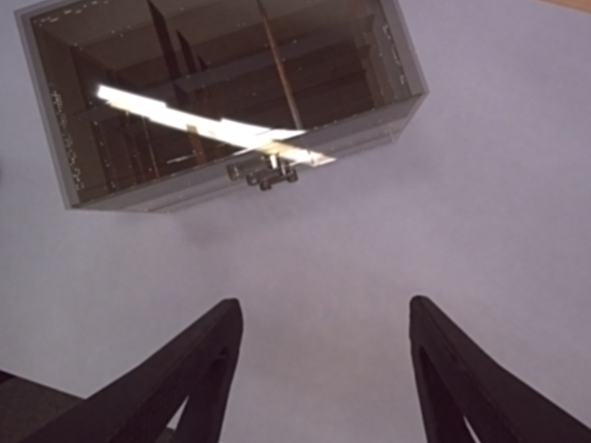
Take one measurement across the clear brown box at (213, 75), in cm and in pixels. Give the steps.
Physical span ≈ 23.1 cm
Opposite edges: (44, 130), (402, 14)
Span in pixels = √((402 − 44)² + (130 − 14)²) = 376 px
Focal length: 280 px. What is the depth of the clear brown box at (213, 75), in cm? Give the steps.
Distance = focal length × physical span ÷ span in pixels = 280 × 23.1 ÷ 376 = 17.2 cm
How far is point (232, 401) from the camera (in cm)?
27.0
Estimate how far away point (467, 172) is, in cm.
26.6
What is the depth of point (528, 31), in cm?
26.6
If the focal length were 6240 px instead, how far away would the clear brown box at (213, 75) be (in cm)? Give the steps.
Distance = focal length × physical span ÷ span in pixels = 6240 × 23.1 ÷ 376 = 383.4 cm
